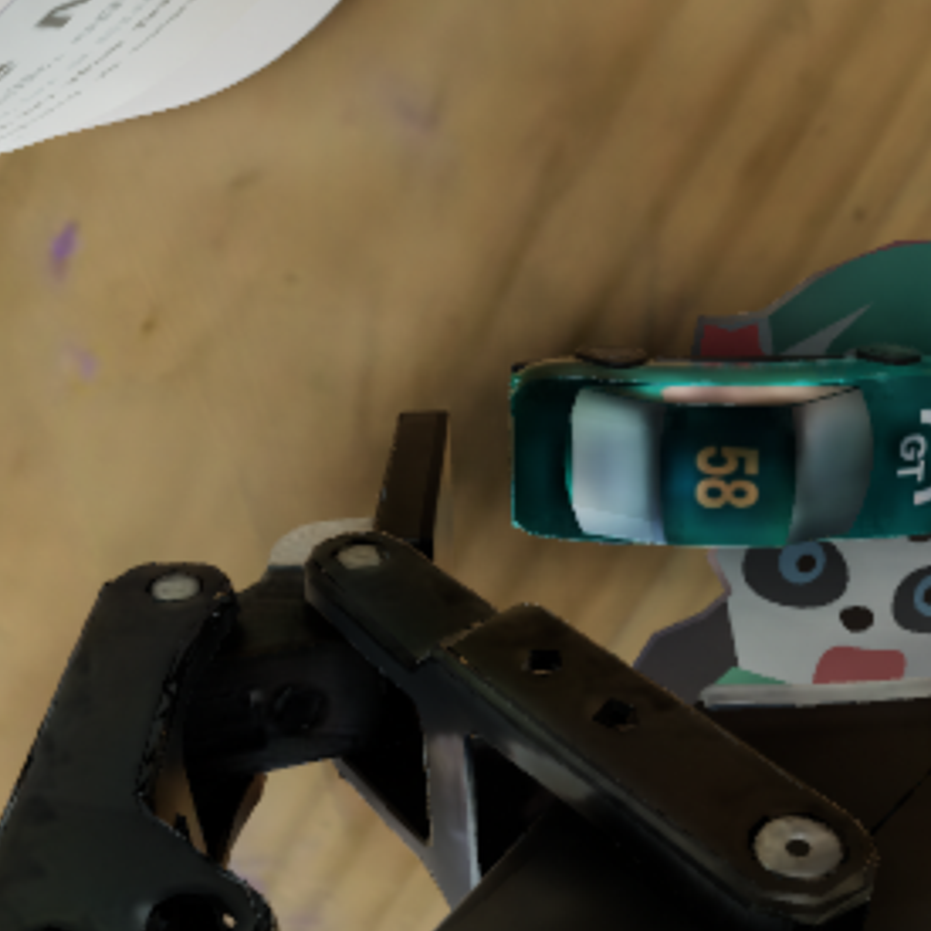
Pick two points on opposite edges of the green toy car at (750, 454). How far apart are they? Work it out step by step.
Real span ≈ 2.6 cm
Opposite edges: (749, 356), (751, 544)
Apparent span = √((751 − 749)² + (544 − 356)²) = 188 px
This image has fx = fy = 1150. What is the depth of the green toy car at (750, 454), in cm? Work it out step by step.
Distance = focal length × real span / apparent span = 1150 × 2.6 / 188 = 15.9 cm
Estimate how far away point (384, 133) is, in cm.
15.3
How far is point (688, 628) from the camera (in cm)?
17.2
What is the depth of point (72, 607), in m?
0.17
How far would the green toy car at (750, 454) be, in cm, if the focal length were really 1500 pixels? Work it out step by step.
Distance = focal length × real span / apparent span = 1500 × 2.6 / 188 = 20.7 cm
